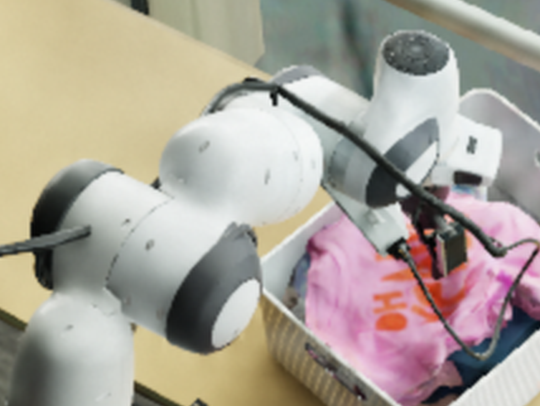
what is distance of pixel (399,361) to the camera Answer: 285 cm
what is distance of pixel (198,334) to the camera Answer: 222 cm
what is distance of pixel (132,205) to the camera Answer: 225 cm
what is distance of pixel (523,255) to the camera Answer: 286 cm
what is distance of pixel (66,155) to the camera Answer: 320 cm
